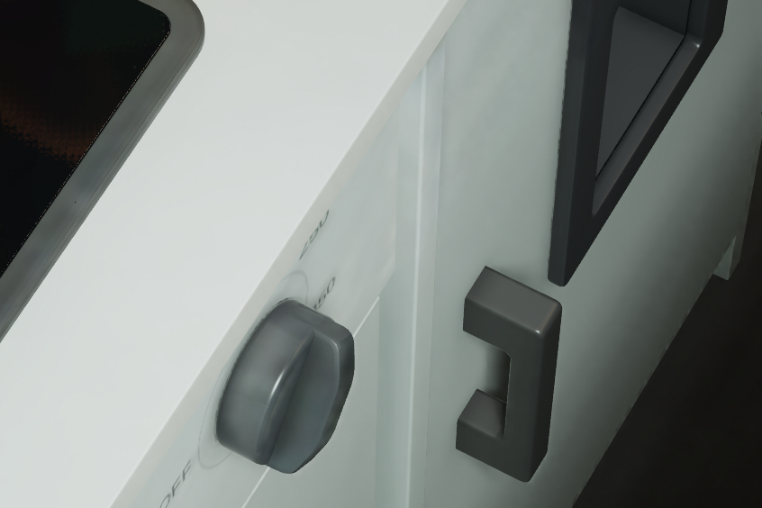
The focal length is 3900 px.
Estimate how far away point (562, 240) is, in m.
1.165
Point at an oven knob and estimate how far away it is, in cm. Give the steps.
Location: (297, 381)
Edges: (252, 461), (326, 315)
Apparent size = √((326 - 252)² + (461 - 315)²) = 164 px
Actual size ≈ 3.9 cm
Distance = focal length × actual size / apparent size = 3900 × 3.9 / 164 = 92.7 cm
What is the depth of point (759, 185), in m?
1.530
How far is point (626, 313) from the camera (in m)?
1.335
